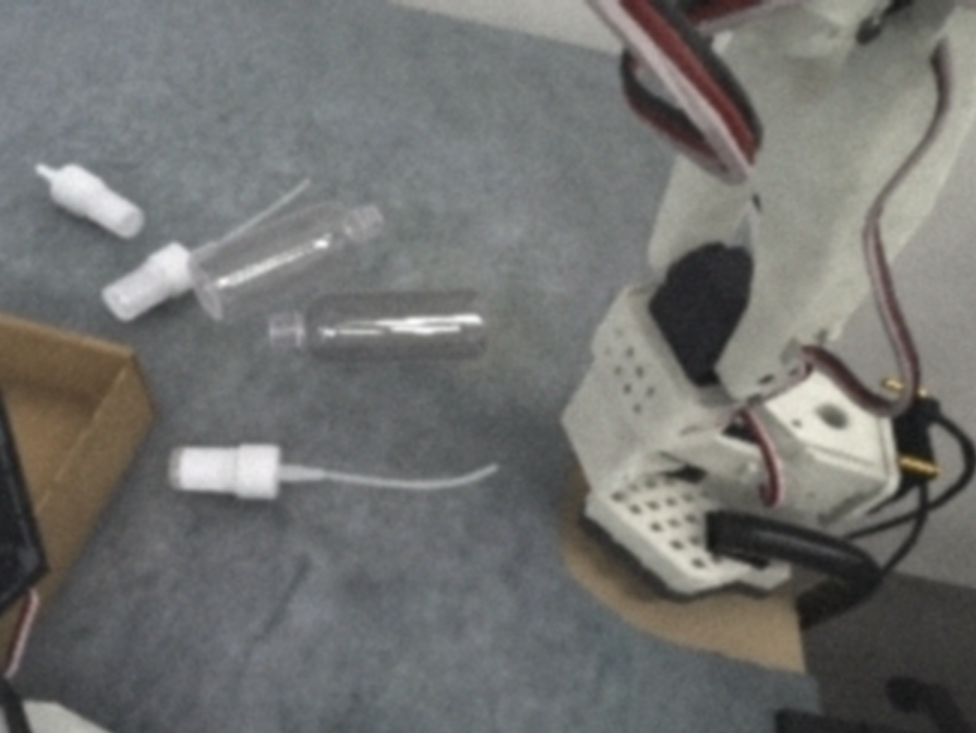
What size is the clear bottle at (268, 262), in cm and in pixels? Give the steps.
Physical size ≈ 10.9 cm
Edge pixels: (197, 294), (379, 213)
Apparent size = √((379 − 197)² + (294 − 213)²) = 199 px
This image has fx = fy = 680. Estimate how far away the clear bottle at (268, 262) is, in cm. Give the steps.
Distance from the camera = focal length × physical size / apparent size = 680 × 10.9 / 199 = 37.2 cm
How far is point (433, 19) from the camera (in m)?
0.56
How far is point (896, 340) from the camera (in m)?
0.13
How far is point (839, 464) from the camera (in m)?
0.25
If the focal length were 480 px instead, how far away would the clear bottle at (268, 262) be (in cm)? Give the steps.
Distance from the camera = focal length × physical size / apparent size = 480 × 10.9 / 199 = 26.3 cm
